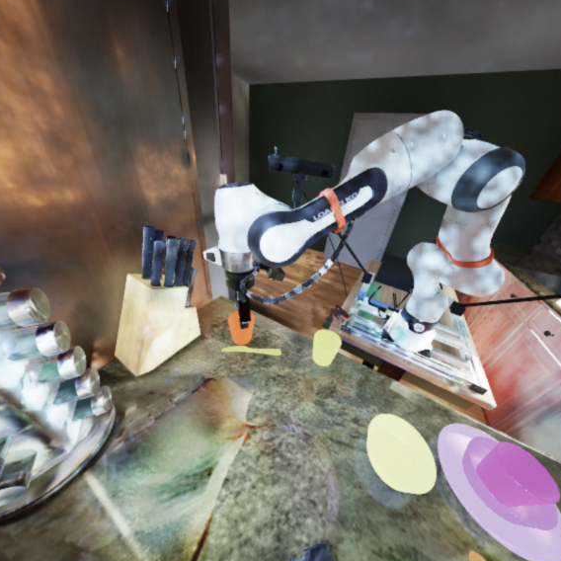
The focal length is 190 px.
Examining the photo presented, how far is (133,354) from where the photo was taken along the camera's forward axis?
0.466 meters

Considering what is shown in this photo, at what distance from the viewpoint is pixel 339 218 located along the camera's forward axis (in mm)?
315

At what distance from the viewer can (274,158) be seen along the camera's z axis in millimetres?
474

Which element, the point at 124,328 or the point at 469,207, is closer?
the point at 469,207

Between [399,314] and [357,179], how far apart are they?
2.128 feet

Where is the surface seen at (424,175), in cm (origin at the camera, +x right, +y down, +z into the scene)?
(26.2, -19.0, 33.7)

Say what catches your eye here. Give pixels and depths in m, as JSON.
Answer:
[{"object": "purple plate", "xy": [456, 436], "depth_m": 0.403}, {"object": "purple bowl", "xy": [548, 522], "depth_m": 0.271}, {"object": "wooden knife block", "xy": [143, 318], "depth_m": 0.444}, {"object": "purple cup", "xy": [500, 475], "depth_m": 0.298}]

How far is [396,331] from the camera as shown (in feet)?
2.406

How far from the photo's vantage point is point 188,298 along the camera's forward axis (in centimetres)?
52.4

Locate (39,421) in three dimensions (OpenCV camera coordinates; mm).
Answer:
(-350, 206, 293)

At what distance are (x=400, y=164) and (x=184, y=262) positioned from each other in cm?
49.2

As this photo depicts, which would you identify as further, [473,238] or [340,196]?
[473,238]

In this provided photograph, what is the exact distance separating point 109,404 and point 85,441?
0.202ft

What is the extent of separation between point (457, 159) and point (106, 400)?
2.591 ft

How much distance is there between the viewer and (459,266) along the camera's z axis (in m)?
0.506

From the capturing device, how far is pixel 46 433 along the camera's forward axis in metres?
0.304

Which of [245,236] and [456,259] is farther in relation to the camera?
[456,259]

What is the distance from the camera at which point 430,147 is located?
1.013ft
